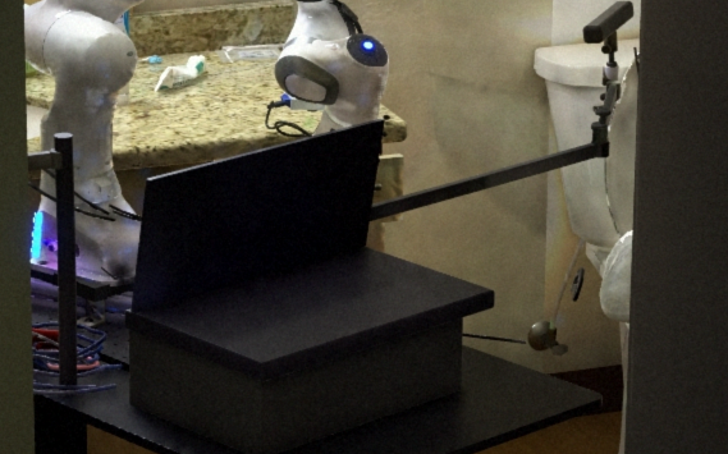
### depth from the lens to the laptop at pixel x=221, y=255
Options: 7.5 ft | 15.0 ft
15.0 ft

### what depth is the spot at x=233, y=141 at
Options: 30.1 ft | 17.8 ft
17.8 ft

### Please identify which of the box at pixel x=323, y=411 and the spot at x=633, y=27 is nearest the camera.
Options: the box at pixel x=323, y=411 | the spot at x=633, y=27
the box at pixel x=323, y=411

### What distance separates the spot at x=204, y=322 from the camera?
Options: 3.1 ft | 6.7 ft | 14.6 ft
14.6 ft

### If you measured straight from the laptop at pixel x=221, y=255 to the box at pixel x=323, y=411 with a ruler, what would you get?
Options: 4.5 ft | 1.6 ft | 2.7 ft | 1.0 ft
1.0 ft

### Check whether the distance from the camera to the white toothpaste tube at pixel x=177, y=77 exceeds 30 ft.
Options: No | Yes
No

